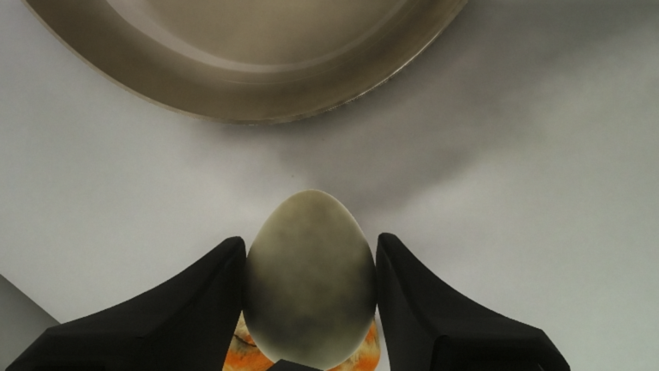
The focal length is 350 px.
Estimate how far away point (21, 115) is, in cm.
20.3
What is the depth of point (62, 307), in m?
0.271
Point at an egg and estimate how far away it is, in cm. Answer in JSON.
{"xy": [284, 292], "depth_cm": 9.9}
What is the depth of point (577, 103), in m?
0.156
